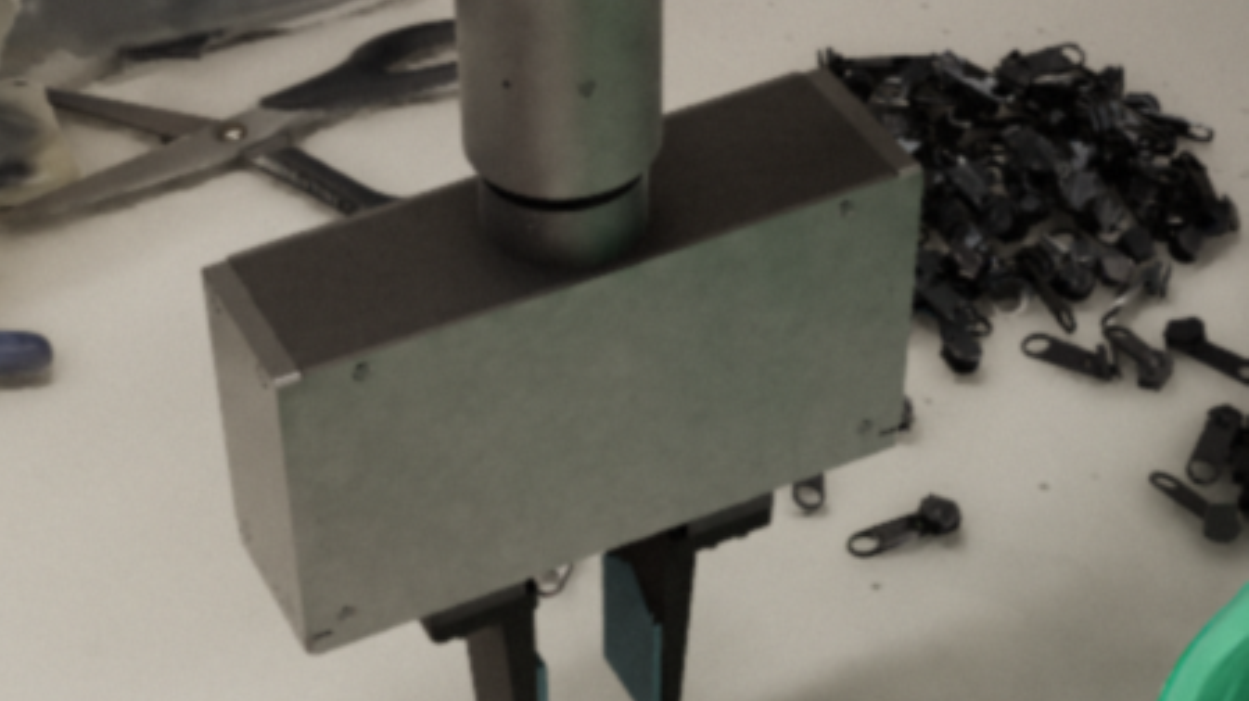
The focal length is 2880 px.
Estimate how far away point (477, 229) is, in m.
0.617
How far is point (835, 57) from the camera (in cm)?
94.8
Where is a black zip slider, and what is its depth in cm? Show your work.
Pixel: (972, 184)
Opposite edges: (931, 157), (1009, 225)
Span in pixels = sqrt((1009 - 931)**2 + (225 - 157)**2) = 103 px
Physical span ~ 3.2 cm
Distance from the camera = focal length * physical span / span in pixels = 2880 * 3.2 / 103 = 89.5 cm
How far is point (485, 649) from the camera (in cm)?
70.1
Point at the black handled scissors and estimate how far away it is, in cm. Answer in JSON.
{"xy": [274, 118], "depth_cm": 95.1}
